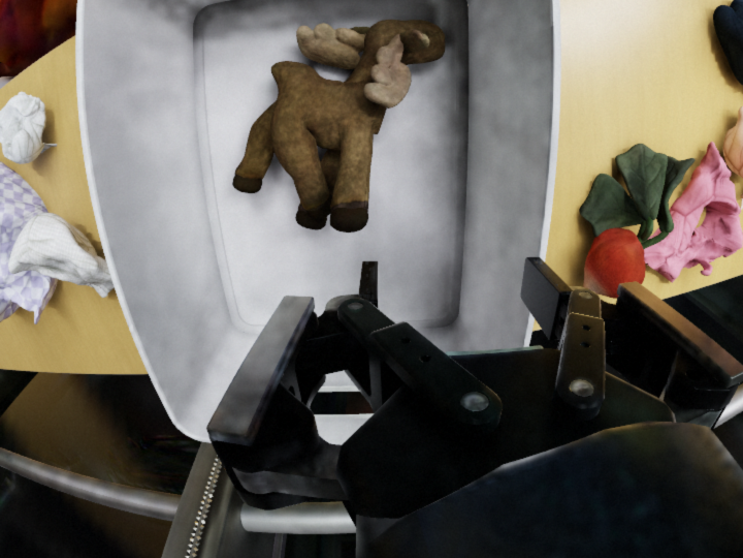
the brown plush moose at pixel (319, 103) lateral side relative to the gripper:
left
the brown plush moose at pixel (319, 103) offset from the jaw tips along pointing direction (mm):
142
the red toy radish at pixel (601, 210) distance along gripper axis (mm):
189
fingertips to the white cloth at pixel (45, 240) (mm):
403
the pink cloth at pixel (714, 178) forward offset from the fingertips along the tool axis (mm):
183
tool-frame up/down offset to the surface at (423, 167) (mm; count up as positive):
20
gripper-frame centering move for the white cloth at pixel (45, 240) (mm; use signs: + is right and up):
[-389, -11]
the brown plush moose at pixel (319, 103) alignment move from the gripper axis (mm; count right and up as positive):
[-82, 82]
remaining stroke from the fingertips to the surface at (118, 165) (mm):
59
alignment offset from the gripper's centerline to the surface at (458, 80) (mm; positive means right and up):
[40, 106]
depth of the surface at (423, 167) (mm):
343
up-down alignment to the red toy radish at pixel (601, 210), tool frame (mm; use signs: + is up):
-17
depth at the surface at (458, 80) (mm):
313
